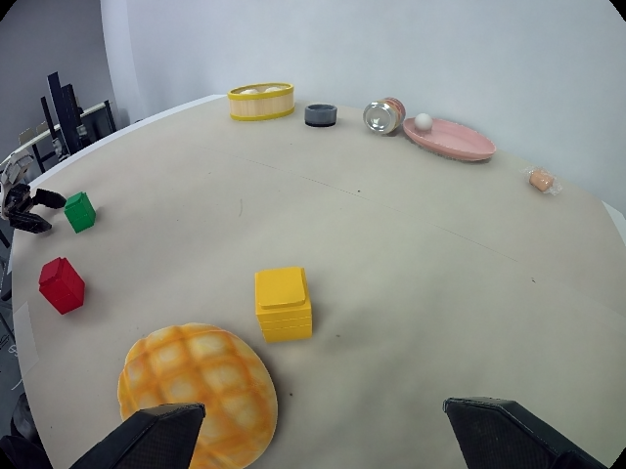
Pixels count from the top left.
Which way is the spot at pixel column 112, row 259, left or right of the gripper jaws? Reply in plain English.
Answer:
Pretty sure it's left.
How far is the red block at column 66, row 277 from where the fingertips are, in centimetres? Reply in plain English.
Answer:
The red block at column 66, row 277 is 24.5 centimeters away.
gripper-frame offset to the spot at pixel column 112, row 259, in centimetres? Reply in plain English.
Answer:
The TCP reaches the spot at pixel column 112, row 259 after a tool-frame translation of 21.8 centimeters to the left, 4.4 centimeters up and 14.6 centimeters forward.
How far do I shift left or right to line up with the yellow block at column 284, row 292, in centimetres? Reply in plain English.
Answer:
I'd say 2.2 centimeters to the left.
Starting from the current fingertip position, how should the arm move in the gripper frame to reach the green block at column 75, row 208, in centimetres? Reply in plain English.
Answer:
Travel 31.1 centimeters to the left, 10.5 centimeters up and 15.8 centimeters forward.
